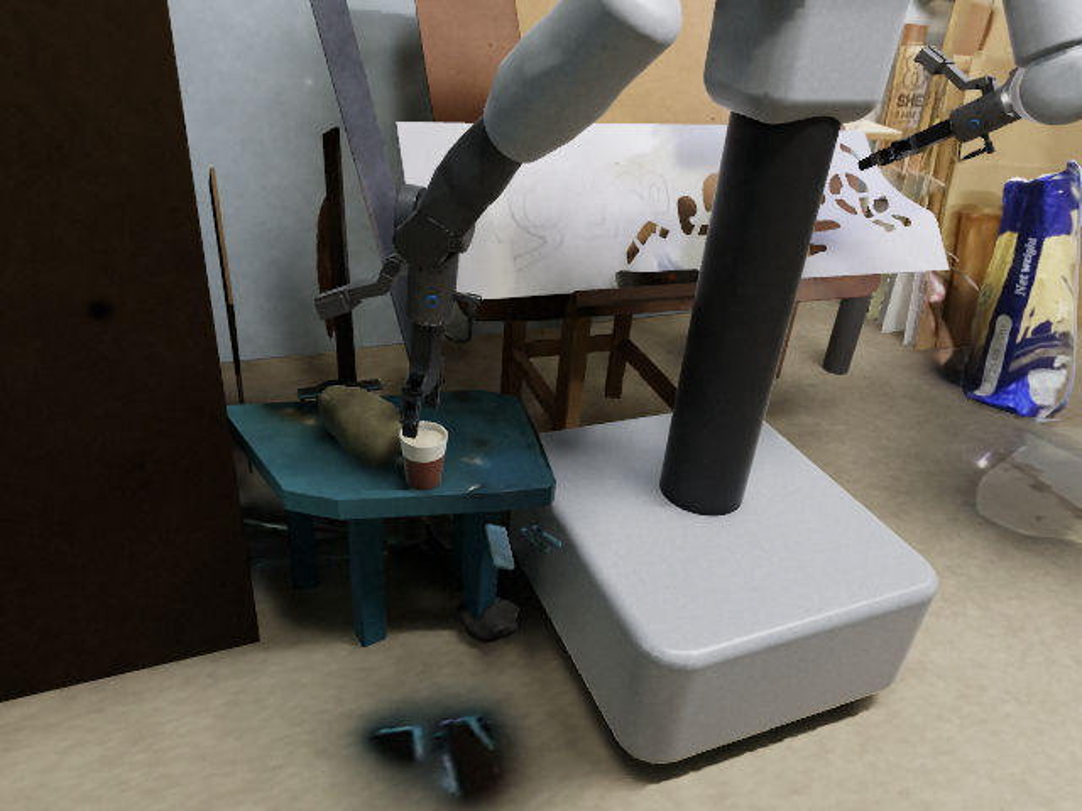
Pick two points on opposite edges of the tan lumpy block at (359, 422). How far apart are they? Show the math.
Physical size ≈ 8.3 cm
Endpoints: (340, 442), (383, 399)
Size in the image = √((383 − 340)² + (442 − 399)²) = 61 px
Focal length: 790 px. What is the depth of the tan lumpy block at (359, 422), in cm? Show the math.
Distance from the camera = focal length × physical size / size in the image = 790 × 8.3 / 61 = 107.5 cm
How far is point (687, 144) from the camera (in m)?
1.45
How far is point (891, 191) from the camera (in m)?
1.58
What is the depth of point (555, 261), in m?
1.32
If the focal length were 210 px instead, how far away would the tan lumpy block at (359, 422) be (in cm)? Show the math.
Distance from the camera = focal length × physical size / size in the image = 210 × 8.3 / 61 = 28.6 cm
